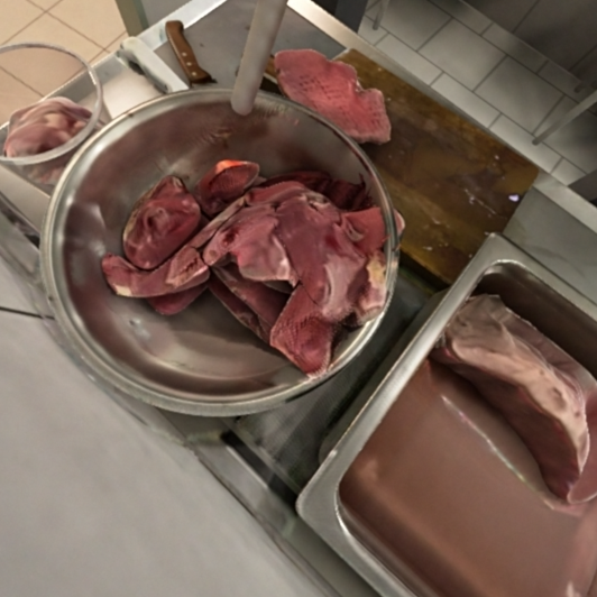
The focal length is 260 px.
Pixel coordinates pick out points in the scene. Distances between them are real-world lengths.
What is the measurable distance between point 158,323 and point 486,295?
0.362 metres

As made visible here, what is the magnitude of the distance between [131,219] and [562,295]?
46.1 cm

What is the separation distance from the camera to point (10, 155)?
0.239 metres

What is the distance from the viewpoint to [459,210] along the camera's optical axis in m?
0.393

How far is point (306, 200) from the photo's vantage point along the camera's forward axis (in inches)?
9.92

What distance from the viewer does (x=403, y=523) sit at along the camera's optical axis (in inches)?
10.41

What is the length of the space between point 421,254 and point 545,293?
0.123 m

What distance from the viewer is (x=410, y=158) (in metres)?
0.399

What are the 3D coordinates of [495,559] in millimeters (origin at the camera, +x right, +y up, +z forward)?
(181, -251, 274)

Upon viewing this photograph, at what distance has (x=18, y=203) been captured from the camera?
0.298 meters

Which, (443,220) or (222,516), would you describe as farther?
(443,220)

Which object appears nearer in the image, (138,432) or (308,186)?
(138,432)

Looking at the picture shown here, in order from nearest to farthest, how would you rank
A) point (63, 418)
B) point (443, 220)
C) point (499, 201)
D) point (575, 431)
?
1. point (63, 418)
2. point (575, 431)
3. point (443, 220)
4. point (499, 201)

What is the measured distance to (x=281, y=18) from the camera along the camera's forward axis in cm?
18.2

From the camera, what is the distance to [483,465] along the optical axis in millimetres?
294

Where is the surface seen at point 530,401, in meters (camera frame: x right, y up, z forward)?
(0.197, -0.092, 0.261)

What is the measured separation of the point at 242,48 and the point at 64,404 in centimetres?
55.6
